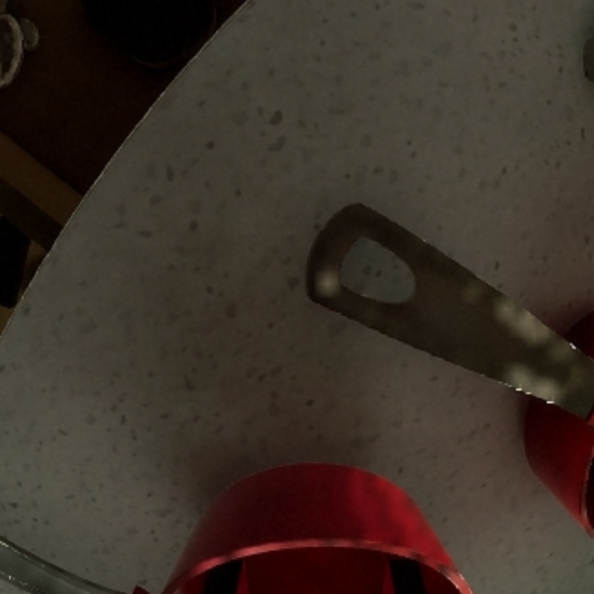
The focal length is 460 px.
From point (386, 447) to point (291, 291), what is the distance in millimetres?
53

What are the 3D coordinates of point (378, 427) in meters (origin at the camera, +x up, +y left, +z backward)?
(-0.036, -0.022, -0.123)

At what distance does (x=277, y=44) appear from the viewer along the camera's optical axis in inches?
3.98

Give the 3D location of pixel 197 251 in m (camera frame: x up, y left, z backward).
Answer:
(0.011, 0.024, -0.108)

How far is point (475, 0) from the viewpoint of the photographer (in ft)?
0.344

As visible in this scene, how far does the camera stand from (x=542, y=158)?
116 mm

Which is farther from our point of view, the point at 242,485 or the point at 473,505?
the point at 473,505

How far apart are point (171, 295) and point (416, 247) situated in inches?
2.32

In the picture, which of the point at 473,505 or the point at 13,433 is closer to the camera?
the point at 13,433

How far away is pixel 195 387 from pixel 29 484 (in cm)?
6.1

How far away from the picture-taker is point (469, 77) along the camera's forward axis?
0.357ft

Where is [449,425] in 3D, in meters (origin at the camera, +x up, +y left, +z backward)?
(-0.038, -0.044, -0.127)

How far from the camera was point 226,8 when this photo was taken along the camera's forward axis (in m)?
0.235

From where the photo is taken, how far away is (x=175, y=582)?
0.237 feet

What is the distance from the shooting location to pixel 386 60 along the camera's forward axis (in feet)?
0.345

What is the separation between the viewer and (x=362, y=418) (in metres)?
0.122

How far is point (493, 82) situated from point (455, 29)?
1.8cm

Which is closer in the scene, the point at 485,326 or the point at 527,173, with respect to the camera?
the point at 485,326

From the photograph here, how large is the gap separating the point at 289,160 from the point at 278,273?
0.027m

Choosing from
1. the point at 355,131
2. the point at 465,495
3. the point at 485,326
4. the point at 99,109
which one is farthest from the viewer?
the point at 99,109

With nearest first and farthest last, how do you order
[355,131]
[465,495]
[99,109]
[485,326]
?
[485,326]
[355,131]
[465,495]
[99,109]

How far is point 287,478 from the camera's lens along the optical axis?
92 mm

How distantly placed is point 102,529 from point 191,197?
99 mm
